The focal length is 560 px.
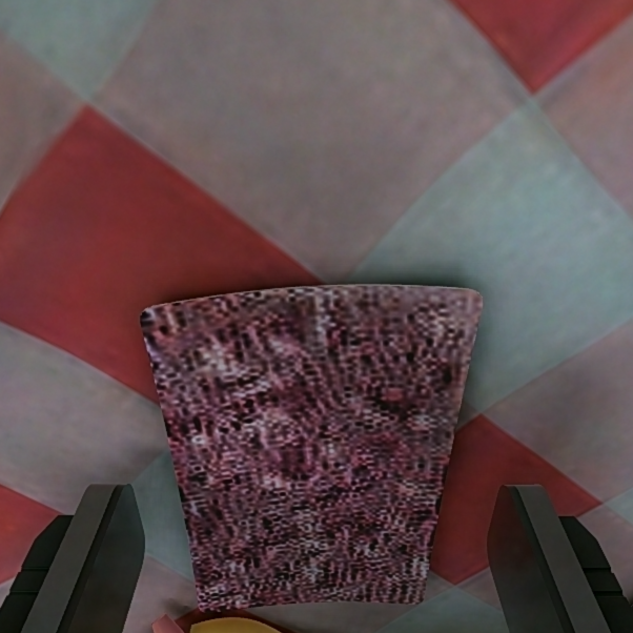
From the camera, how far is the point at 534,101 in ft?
0.258

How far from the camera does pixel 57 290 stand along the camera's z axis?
9.5cm

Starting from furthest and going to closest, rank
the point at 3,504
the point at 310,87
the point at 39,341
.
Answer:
the point at 3,504, the point at 39,341, the point at 310,87

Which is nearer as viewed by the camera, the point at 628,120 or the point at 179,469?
the point at 628,120

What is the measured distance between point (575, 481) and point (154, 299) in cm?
9.4

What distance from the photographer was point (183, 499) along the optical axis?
4.60 inches

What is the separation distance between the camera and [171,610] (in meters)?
0.145

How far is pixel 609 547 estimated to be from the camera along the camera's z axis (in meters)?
0.130

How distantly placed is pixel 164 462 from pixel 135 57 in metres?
0.077

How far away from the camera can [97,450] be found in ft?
0.375

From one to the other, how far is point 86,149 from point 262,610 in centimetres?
12.0

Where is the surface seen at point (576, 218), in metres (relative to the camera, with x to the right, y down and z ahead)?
(0.041, -0.015, 0.088)

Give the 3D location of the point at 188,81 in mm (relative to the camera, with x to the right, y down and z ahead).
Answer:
(-18, -32, 77)

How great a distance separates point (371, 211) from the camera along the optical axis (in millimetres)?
87

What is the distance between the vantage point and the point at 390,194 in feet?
0.281

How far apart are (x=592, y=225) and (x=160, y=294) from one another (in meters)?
0.071

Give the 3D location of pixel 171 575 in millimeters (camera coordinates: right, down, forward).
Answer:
(-36, 64, 137)

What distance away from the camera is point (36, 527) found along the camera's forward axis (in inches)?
5.01

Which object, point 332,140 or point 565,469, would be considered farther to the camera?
point 565,469

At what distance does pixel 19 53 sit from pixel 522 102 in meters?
0.069

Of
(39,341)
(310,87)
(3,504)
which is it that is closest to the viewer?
(310,87)

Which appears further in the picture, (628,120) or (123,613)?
(123,613)

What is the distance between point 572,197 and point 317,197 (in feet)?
0.129
